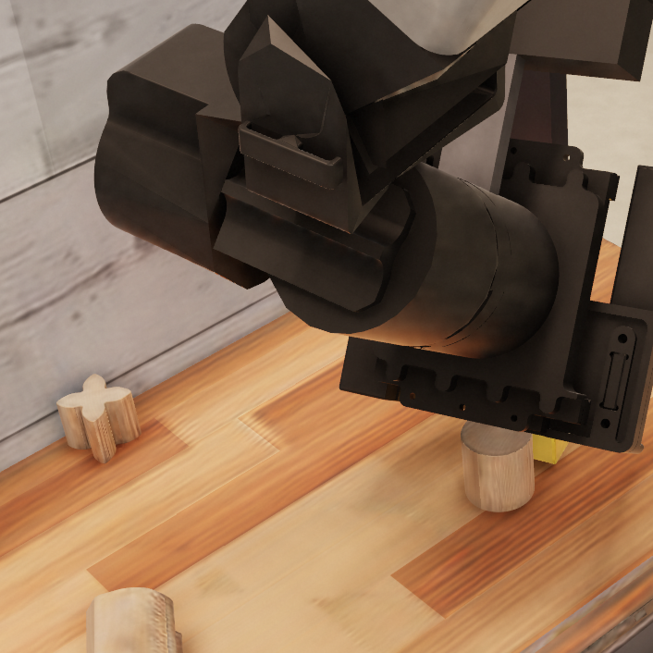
The distance from the camera to the wooden cross-shaped block at [88, 425] is 25.9 inches.
Of point [318, 330] and point [536, 47], the one sitting further away is point [318, 330].
Between the wooden cross-shaped block at [88, 425] and point [536, 47], the distance is 10.3 inches.
Comparing point [648, 215] and point [118, 506], the more distant object is point [118, 506].
